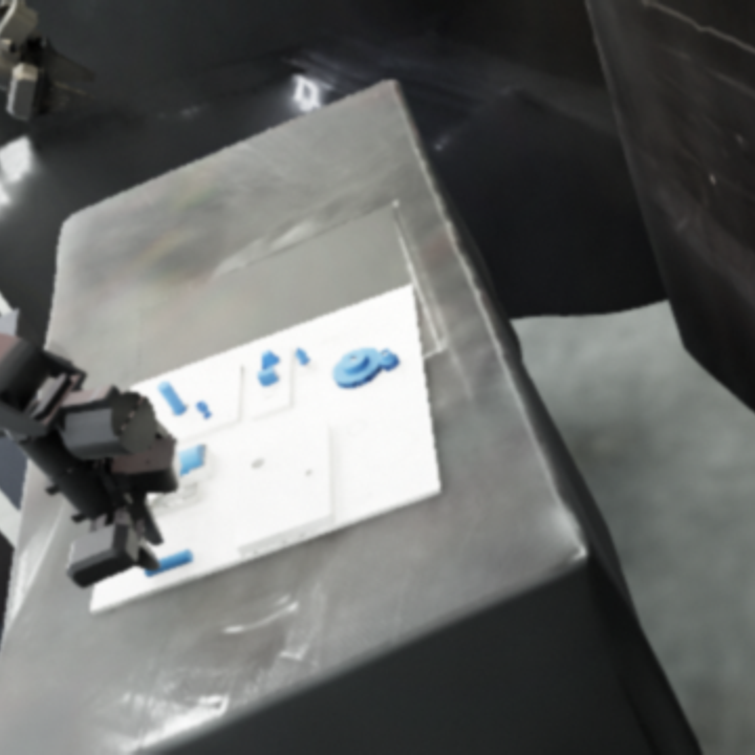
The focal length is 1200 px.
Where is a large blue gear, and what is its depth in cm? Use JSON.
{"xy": [370, 368], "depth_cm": 137.9}
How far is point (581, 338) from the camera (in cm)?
256.7
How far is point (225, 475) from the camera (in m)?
1.330
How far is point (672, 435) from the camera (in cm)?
225.9
